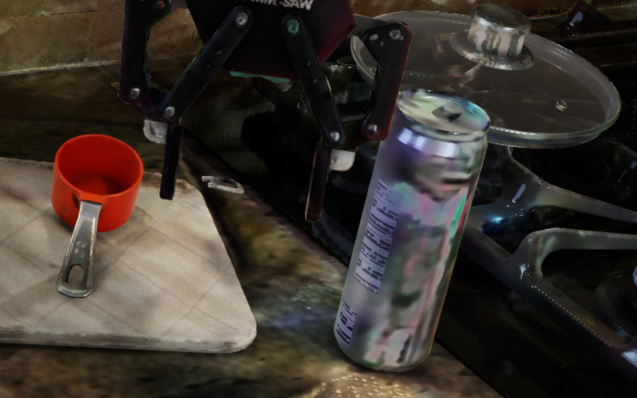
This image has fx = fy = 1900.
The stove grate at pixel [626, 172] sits 128.4 centimetres from the camera.
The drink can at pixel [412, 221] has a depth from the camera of 103.0 centimetres.
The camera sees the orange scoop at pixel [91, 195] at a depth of 110.6 centimetres.
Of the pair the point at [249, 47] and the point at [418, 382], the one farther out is the point at [418, 382].
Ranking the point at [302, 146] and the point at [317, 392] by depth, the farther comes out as the point at [302, 146].
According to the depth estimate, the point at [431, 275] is 104.8 centimetres from the camera.
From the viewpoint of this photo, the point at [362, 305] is 106.2 centimetres away.
